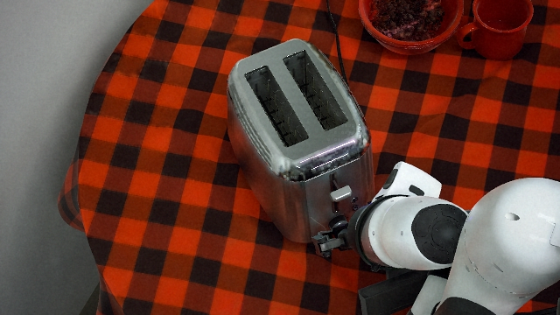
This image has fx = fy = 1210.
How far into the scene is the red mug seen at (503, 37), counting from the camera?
approx. 6.0 ft
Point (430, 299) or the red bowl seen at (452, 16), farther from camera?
the red bowl seen at (452, 16)
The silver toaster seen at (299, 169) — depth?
approx. 5.2 ft
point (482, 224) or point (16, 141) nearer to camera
point (482, 224)
